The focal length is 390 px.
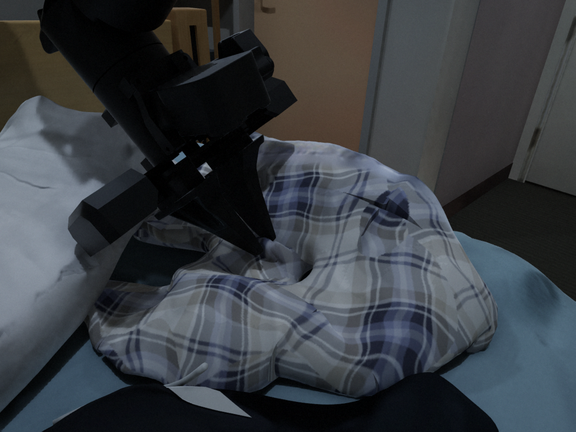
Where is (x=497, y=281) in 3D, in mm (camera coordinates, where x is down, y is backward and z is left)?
(55, -328, -176)

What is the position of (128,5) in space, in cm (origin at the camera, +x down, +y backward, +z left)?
(-10.8, -20.2, 8.2)

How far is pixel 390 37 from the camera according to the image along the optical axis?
1.586 metres

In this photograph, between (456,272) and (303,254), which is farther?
(303,254)

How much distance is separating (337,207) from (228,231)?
0.083m

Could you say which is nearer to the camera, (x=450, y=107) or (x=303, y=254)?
(x=303, y=254)

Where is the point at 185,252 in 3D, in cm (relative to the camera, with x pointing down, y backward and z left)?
(3.4, -36.7, 9.6)

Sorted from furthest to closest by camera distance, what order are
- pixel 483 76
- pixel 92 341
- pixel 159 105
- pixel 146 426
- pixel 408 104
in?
pixel 483 76 > pixel 408 104 > pixel 92 341 > pixel 159 105 > pixel 146 426

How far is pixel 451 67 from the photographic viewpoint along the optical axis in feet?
5.034

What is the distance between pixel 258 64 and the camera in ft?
0.752

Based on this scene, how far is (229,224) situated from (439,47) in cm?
147.3

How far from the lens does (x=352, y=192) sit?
0.299 m

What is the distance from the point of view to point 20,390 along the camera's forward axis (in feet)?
0.727

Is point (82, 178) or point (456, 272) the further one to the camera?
point (82, 178)

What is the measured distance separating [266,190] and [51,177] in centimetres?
16.7

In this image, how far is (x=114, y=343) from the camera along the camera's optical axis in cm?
24.6

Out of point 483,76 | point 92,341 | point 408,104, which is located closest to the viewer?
point 92,341

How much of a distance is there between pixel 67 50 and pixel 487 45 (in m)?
1.854

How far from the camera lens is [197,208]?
0.283 metres

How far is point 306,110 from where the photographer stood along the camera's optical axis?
2163 millimetres

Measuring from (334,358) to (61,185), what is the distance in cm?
23.6

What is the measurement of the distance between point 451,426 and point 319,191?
194 mm

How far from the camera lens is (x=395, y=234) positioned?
276 mm
